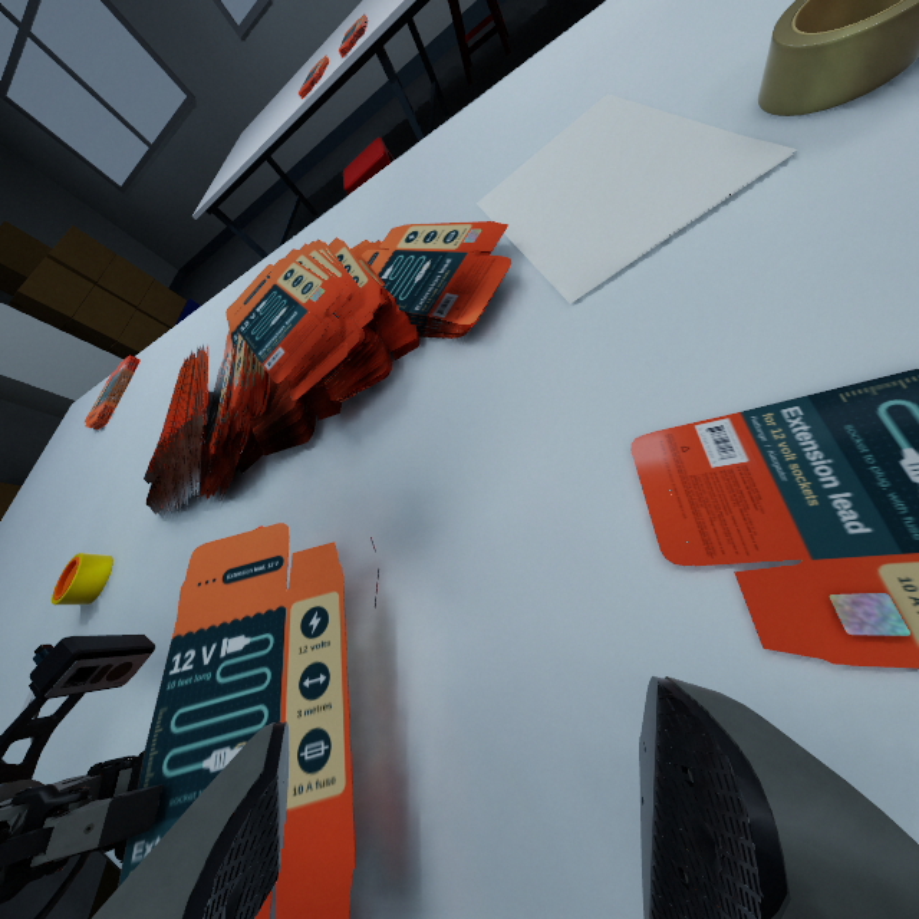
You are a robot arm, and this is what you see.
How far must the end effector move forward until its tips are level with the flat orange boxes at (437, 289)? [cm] About 33.5 centimeters along the axis.
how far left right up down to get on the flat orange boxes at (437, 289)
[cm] 3.0 centimeters left and 26.7 centimeters up should do it.
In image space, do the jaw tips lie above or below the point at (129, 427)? In the image, the jaw tips are below the point at (129, 427).
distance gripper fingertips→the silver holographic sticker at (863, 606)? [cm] The gap is 22.2 centimeters.
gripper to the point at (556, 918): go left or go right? For the point at (556, 918), it's right.
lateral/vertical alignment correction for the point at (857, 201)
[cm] Move the gripper 29.9 centimeters right and 25.3 centimeters up.
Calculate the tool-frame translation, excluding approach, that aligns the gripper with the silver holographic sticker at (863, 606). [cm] In the end effector's frame, pointing the fingers straight at the silver holographic sticker at (863, 606) calls for a shift of 20.7 centimeters right and 1.2 centimeters down.
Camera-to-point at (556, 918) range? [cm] Approximately 17.5 centimeters.
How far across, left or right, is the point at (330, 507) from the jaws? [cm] Around 16.2 centimeters left.
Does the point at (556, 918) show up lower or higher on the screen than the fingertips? The point at (556, 918) is lower in the photo.
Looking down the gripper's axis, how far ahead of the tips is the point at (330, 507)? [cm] 30.9 centimeters more.
